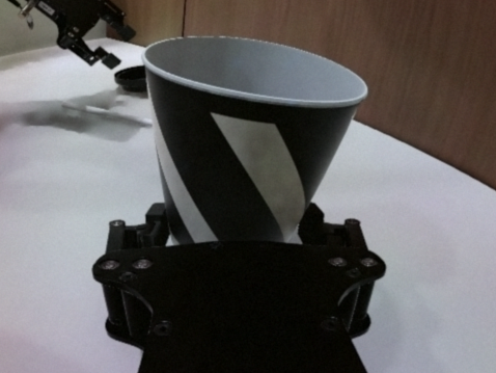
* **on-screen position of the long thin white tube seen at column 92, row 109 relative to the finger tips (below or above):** above
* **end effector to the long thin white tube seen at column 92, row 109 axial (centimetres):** 18.4
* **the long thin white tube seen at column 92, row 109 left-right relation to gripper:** left
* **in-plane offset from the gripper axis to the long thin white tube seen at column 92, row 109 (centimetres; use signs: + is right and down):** (-15.4, -5.4)
